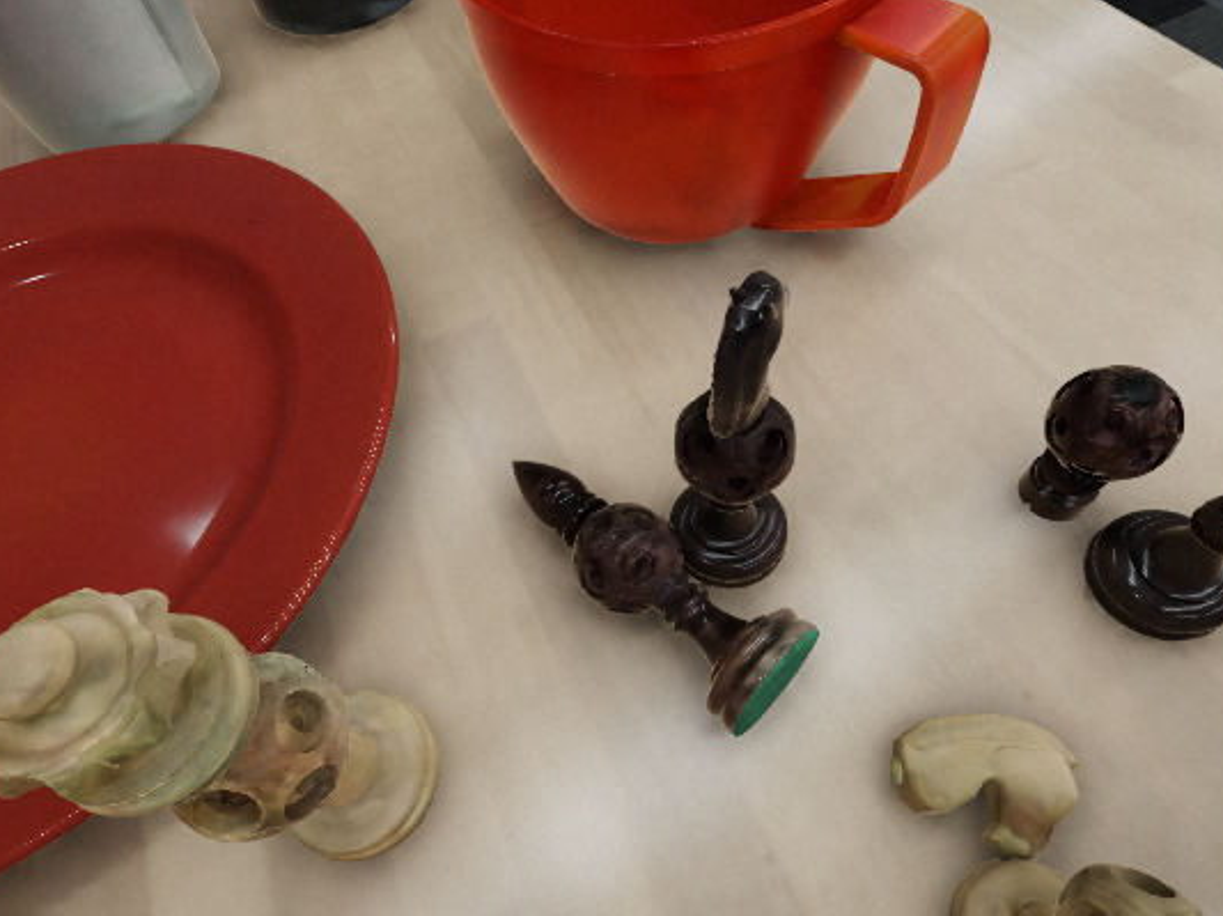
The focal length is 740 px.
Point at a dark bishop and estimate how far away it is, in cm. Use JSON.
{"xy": [753, 660], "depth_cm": 15.1}
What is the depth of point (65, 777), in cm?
8.5
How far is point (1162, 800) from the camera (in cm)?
15.5
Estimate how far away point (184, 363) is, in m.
0.246
